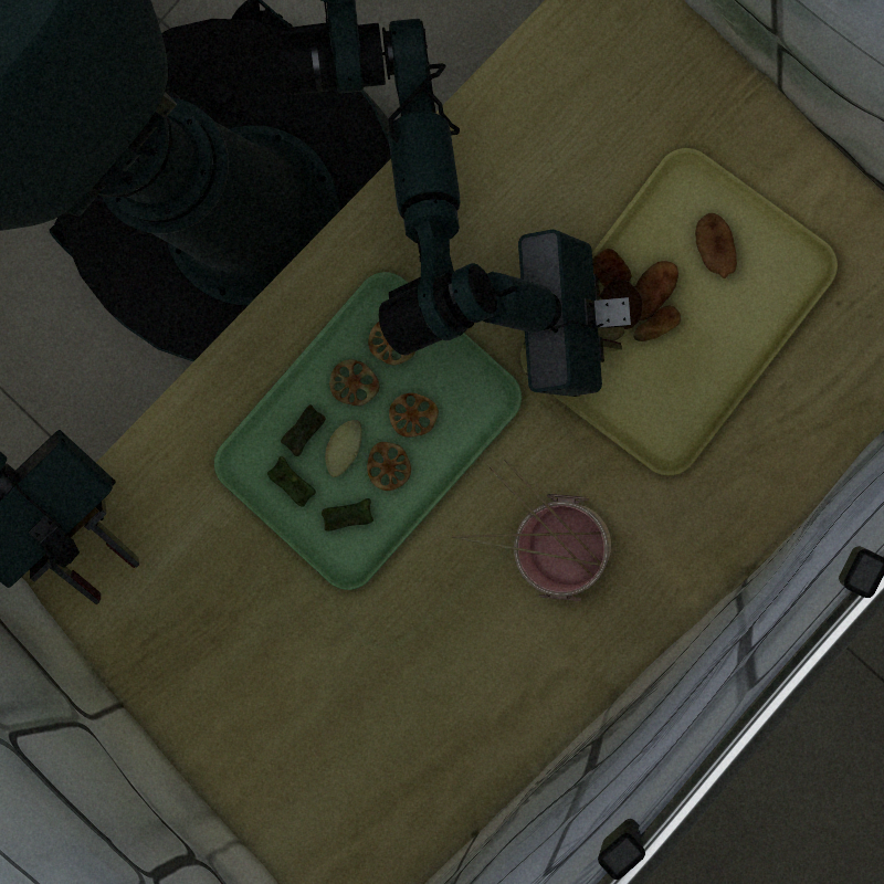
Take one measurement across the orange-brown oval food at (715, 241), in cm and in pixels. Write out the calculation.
Real size ≈ 7.0 cm
Edges: (706, 214), (727, 277)
Size in pixels = √((727 - 706)² + (277 - 214)²) = 66 px
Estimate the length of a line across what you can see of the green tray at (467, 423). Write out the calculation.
Real size ≈ 22.4 cm
Edges: (292, 364), (442, 498)
Size in pixels = √((442 - 292)² + (498 - 364)²) = 201 px
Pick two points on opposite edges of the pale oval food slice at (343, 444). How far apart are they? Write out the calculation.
Real size ≈ 6.6 cm
Edges: (329, 473), (356, 420)
Size in pixels = √((356 - 329)² + (473 - 420)²) = 59 px
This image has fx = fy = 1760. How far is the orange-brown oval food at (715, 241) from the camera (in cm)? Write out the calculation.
Depth = focal length × real size / size in pixels = 1760 × 7.0 / 66 = 186.7 cm
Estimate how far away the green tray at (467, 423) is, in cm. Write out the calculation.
Depth = focal length × real size / size in pixels = 1760 × 22.4 / 201 = 196.1 cm
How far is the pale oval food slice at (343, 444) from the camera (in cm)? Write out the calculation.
Depth = focal length × real size / size in pixels = 1760 × 6.6 / 59 = 196.9 cm
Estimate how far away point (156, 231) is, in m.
2.042
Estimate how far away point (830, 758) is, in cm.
258.0
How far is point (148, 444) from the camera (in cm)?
197.9
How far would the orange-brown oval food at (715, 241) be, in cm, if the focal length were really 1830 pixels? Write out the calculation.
Depth = focal length × real size / size in pixels = 1830 × 7.0 / 66 = 194.1 cm
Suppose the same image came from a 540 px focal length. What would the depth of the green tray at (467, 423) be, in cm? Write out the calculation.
Depth = focal length × real size / size in pixels = 540 × 22.4 / 201 = 60.2 cm
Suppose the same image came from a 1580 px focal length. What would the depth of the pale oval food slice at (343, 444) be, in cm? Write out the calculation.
Depth = focal length × real size / size in pixels = 1580 × 6.6 / 59 = 176.7 cm
